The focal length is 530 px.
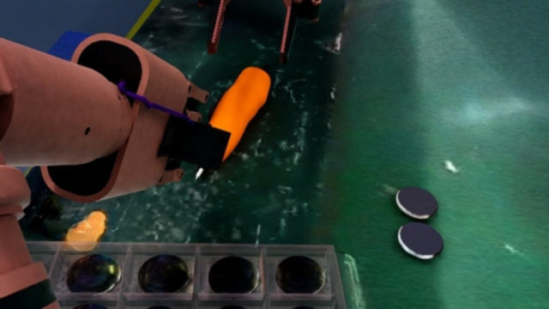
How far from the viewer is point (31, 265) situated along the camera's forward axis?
0.14 m

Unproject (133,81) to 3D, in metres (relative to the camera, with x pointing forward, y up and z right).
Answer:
(0.277, 0.038, -0.073)

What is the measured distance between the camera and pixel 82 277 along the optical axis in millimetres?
461

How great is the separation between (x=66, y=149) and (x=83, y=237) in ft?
1.04

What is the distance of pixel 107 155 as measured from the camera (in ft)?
0.91

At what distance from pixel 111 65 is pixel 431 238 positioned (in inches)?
14.92

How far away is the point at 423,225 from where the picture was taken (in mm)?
550

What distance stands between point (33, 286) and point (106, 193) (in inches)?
5.77

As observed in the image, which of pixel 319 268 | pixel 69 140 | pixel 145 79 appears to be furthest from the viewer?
pixel 319 268

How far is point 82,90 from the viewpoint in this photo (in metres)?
0.22

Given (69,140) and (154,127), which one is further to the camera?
(154,127)

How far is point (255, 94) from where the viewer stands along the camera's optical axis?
0.66 metres

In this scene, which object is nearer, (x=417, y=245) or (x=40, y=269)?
(x=40, y=269)

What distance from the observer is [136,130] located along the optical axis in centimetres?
28.4

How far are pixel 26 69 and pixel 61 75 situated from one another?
25 mm

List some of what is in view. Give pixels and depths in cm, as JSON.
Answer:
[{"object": "orange screwdriver", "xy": [238, 108], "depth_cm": 63.3}]

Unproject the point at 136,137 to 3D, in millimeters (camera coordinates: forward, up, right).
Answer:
(287, 9, -74)

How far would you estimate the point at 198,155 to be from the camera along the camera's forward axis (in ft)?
1.14
